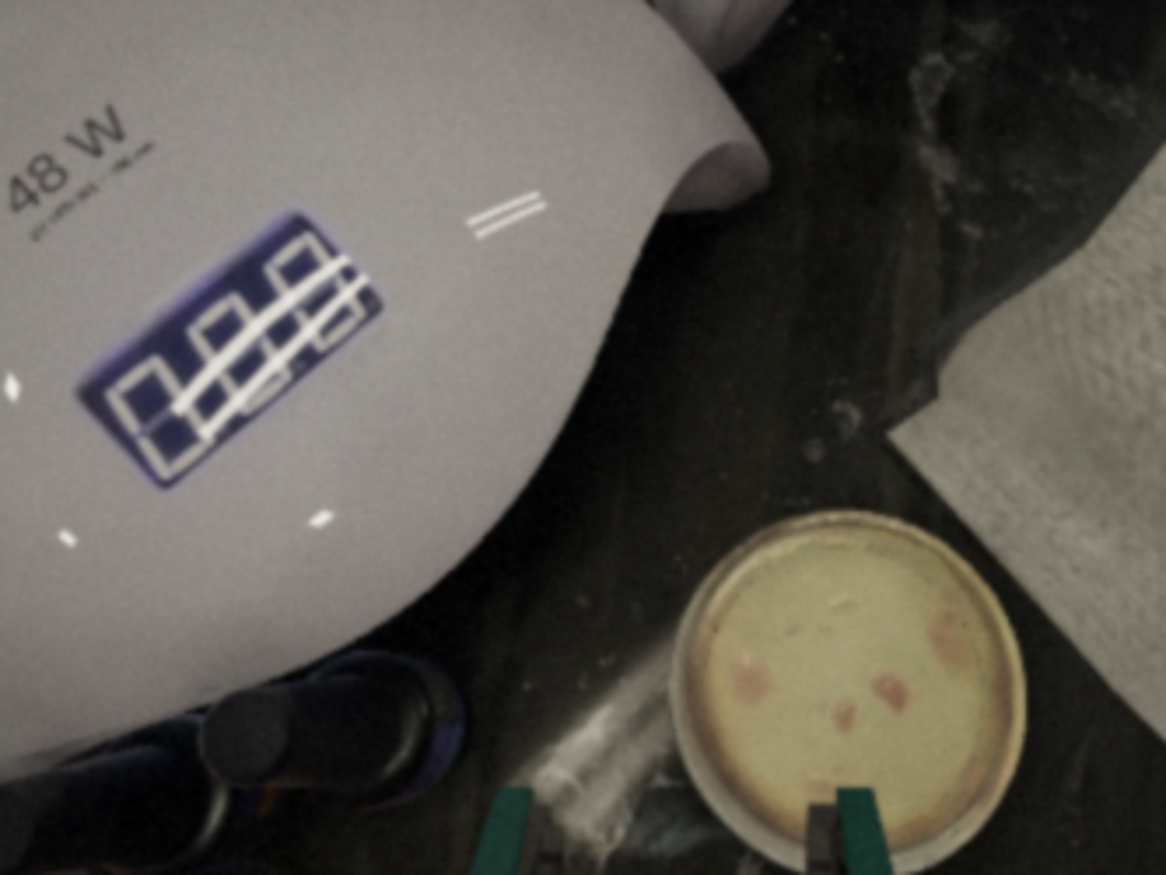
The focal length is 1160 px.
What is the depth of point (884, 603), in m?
0.216
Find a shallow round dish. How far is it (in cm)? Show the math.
Pixel: (863, 614)
Opposite edges: (668, 694), (1025, 694)
Apparent span = 1025 - 668 = 357 px
Real span ≈ 6.3 cm
Distance from the camera = focal length * real span / apparent span = 1160 * 6.3 / 357 = 20.5 cm
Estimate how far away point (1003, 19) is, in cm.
25.9
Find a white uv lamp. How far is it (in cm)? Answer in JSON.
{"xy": [267, 299], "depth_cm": 15.1}
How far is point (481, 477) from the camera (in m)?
0.160
